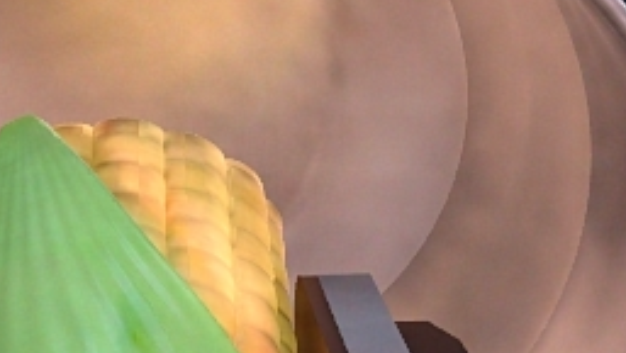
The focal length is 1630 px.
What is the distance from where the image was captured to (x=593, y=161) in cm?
17.7

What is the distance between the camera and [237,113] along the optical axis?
0.193 meters

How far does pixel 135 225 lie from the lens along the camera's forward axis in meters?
0.143

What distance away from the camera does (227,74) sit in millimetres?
190

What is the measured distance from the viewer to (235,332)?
0.471ft

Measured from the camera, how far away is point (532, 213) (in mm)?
193

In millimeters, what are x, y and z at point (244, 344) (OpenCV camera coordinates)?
(-6, 15, 143)

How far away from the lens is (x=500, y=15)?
184 millimetres

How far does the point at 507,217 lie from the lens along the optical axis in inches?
7.73

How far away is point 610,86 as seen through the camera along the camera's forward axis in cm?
16.0

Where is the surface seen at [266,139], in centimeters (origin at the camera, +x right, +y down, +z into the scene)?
(-0.6, -0.4, 19.5)

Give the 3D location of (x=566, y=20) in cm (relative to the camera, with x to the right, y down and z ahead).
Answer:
(2.5, -1.6, 16.7)
